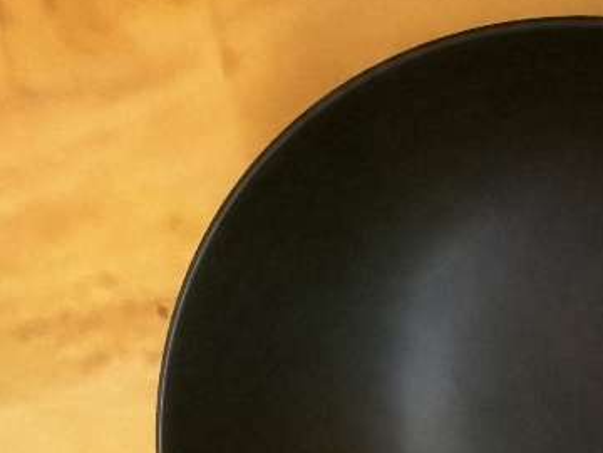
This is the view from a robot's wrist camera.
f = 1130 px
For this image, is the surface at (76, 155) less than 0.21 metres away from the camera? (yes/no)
no
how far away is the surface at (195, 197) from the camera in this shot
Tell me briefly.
Roughly 0.32 metres from the viewpoint.
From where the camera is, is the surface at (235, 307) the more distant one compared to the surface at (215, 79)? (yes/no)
no
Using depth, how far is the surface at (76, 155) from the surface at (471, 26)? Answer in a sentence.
The distance is about 0.13 metres.
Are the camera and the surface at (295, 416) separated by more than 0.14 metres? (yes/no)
yes
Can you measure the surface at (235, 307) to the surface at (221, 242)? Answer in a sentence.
It's about 0.02 metres.
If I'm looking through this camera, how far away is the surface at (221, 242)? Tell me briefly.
Roughly 0.24 metres.
